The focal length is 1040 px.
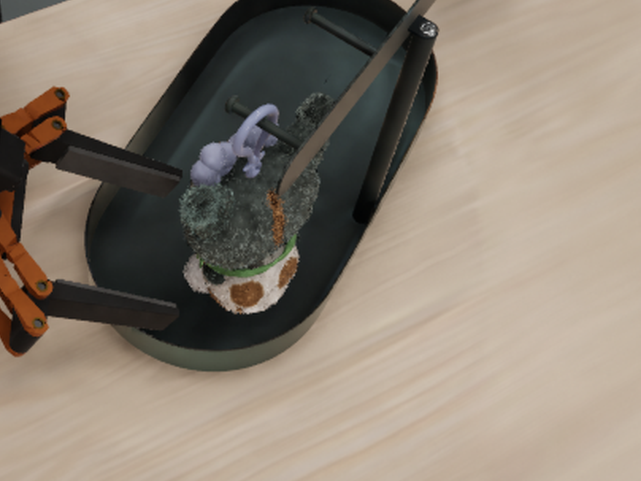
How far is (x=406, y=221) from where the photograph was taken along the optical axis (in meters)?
0.667

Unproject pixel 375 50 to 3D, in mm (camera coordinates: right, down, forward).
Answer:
(26, -89, 488)

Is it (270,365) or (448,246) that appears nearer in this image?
(270,365)

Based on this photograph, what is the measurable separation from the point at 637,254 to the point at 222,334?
0.905 feet

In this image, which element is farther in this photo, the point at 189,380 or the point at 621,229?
the point at 621,229

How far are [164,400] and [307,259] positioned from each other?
125mm

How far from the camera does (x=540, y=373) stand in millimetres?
628

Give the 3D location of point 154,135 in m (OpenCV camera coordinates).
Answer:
(-0.107, -0.067, 0.669)

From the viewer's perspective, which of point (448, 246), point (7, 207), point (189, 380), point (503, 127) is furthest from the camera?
point (503, 127)

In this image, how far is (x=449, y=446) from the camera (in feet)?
1.962

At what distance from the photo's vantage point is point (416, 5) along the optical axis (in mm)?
496

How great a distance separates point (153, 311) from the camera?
516mm

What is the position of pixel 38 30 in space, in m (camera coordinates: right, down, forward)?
(-0.189, -0.141, 0.702)

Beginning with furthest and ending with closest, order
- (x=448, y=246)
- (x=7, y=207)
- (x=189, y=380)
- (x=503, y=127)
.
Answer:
(x=503, y=127), (x=448, y=246), (x=189, y=380), (x=7, y=207)

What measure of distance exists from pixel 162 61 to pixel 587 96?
0.977ft

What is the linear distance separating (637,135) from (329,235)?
0.777 ft

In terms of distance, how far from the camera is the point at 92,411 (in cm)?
58.1

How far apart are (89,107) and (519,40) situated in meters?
0.308

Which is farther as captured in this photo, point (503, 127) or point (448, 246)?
point (503, 127)

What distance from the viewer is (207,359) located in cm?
58.3

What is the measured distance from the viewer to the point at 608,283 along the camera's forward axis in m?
0.664

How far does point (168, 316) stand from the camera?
52.3cm
